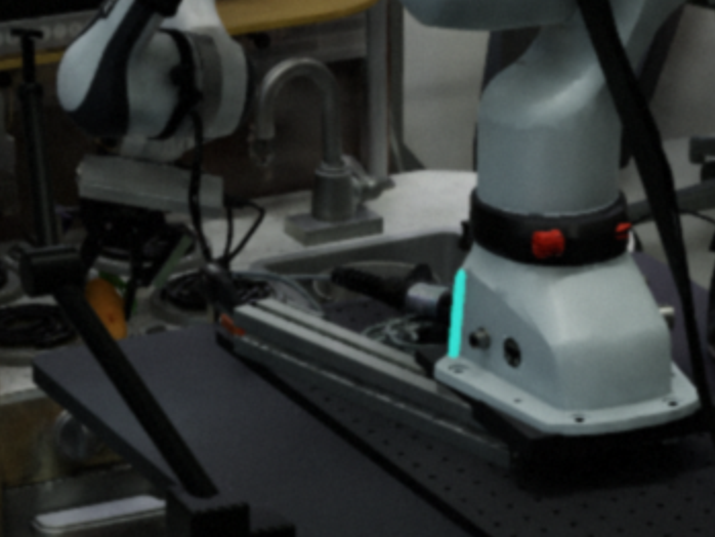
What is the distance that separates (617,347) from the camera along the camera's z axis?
271.1 centimetres

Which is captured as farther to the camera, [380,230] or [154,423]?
[380,230]

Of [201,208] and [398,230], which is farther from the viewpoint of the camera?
[398,230]

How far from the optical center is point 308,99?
3815 millimetres

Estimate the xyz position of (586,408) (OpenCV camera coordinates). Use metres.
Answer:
(0.173, 0.106, 2.711)

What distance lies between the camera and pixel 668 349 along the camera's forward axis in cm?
273.8

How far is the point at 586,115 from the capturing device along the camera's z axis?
8.921ft

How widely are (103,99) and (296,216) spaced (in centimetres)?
56.6

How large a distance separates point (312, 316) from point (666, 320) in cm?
32.7

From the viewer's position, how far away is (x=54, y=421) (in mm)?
3345

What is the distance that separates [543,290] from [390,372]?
17.4 centimetres

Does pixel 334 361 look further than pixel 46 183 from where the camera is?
Yes

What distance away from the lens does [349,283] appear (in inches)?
121.19

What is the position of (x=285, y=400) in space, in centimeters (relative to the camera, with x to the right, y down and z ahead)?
(-5.8, 10.8, 292.3)

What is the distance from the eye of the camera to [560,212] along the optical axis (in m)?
2.74

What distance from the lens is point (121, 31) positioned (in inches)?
124.34

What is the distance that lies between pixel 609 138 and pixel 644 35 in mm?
83
